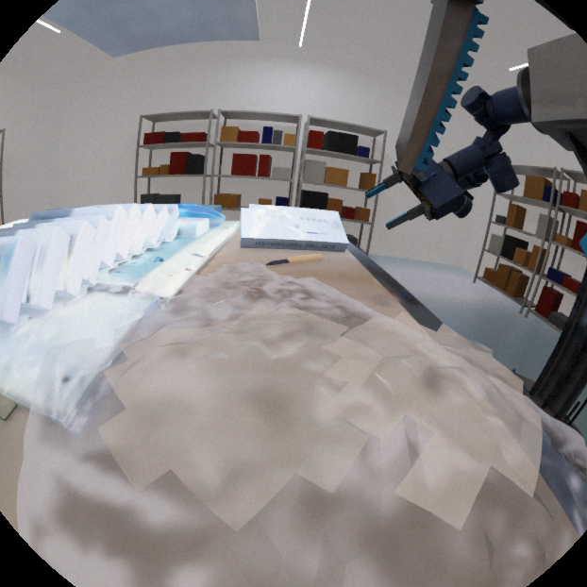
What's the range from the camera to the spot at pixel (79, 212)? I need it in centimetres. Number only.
27.9
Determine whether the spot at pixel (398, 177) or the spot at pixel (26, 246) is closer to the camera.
spot at pixel (26, 246)
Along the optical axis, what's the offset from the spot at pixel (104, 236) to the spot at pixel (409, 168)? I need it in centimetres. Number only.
-20.7
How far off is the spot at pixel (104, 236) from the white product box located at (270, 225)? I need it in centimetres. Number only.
31.2
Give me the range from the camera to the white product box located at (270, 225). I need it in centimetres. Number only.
49.8
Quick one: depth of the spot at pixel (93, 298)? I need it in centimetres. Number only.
22.5
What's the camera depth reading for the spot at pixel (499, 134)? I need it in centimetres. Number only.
48.8
